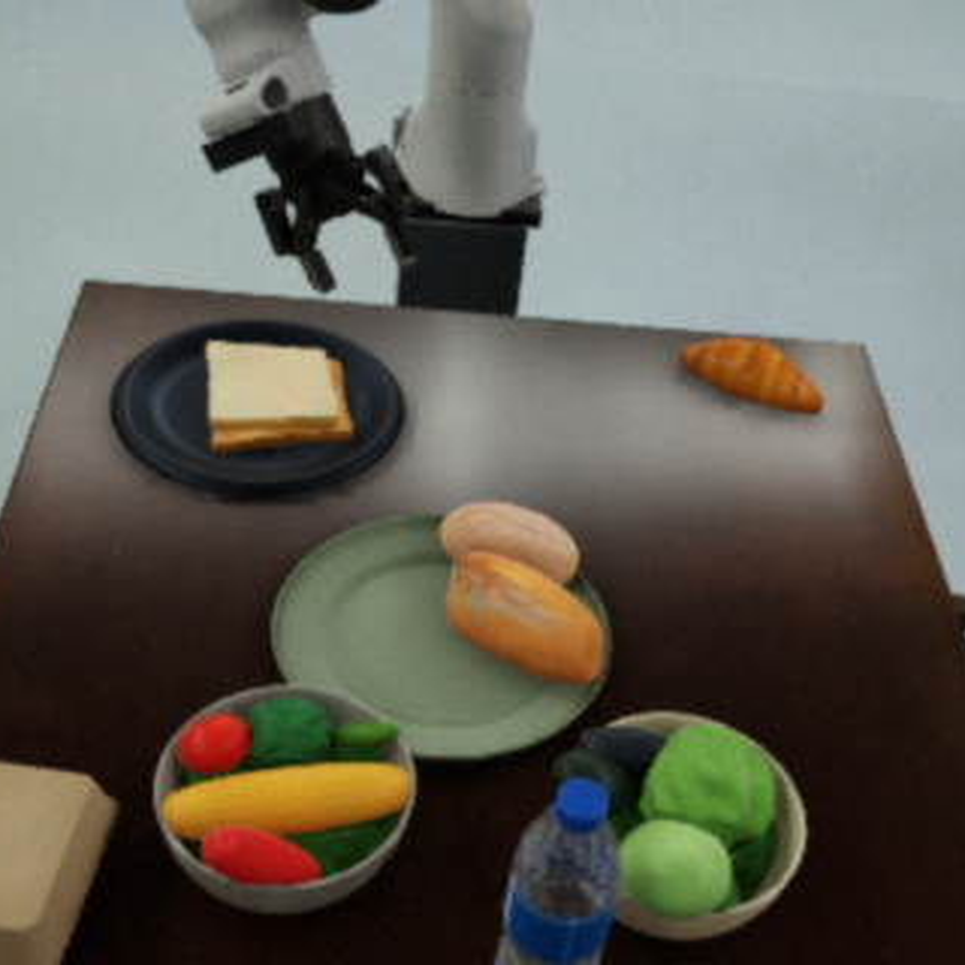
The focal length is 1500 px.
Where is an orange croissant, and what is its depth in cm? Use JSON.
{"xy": [788, 384], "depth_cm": 148.1}
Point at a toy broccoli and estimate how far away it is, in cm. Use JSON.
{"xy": [281, 734], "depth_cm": 100.2}
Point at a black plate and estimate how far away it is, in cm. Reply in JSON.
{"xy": [161, 438], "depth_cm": 131.8}
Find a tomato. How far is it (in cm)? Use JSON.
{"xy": [218, 746], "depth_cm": 99.0}
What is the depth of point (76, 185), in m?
3.061
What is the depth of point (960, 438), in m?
2.819
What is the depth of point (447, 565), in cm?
125.1
